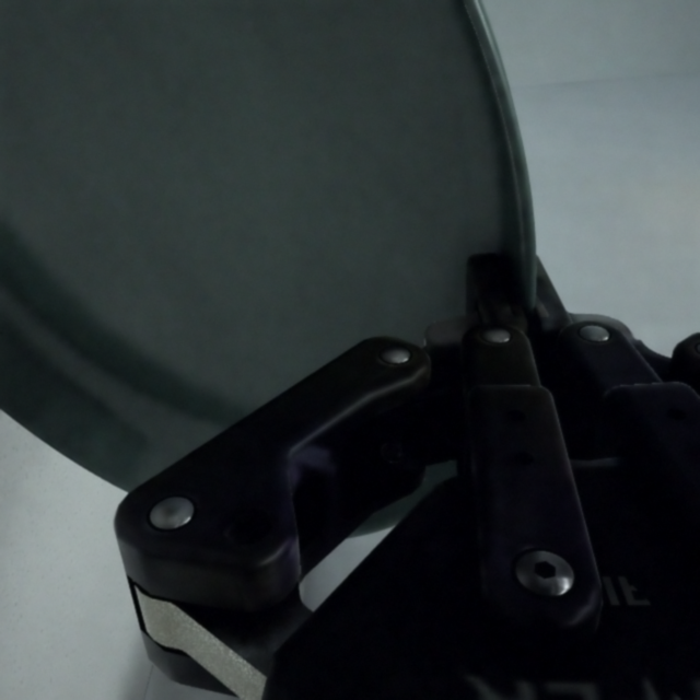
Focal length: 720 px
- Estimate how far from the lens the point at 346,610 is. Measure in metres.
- The camera is 0.079 metres from the point at 346,610.
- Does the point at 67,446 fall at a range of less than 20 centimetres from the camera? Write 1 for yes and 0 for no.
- 0
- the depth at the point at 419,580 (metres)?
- Around 0.082 metres.
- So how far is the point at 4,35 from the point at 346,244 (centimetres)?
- Roughly 11.3 centimetres in a straight line.
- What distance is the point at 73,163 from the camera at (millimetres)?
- Its depth is about 218 millimetres.
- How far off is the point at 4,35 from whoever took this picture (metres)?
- The camera is 0.199 metres from the point at 4,35.
